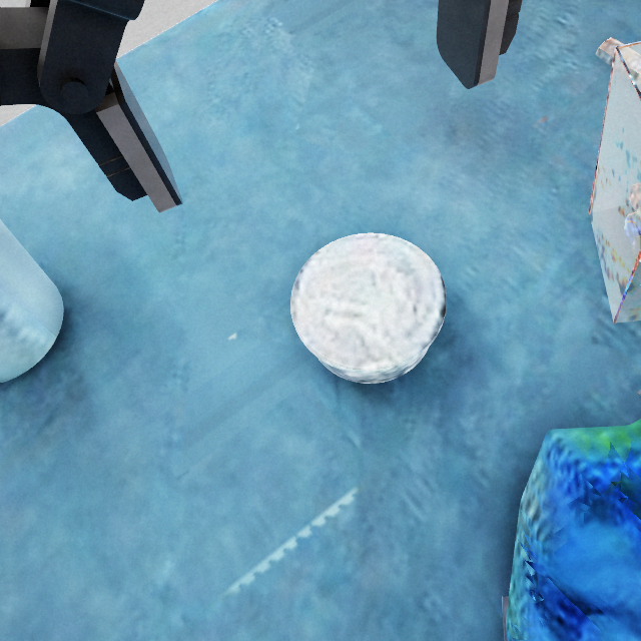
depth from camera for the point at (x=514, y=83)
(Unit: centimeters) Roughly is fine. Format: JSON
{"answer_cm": 31}
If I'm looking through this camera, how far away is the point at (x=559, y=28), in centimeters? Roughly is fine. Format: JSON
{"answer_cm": 33}
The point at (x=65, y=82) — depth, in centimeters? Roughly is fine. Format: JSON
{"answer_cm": 11}
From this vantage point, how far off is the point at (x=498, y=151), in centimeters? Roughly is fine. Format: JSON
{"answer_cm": 29}
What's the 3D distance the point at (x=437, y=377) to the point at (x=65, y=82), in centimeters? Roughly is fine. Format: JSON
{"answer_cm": 18}
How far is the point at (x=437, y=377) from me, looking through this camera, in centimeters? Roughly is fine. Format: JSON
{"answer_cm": 24}
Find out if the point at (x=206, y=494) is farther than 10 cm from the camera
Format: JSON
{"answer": true}
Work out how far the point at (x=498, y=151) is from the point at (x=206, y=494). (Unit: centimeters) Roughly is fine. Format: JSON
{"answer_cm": 22}
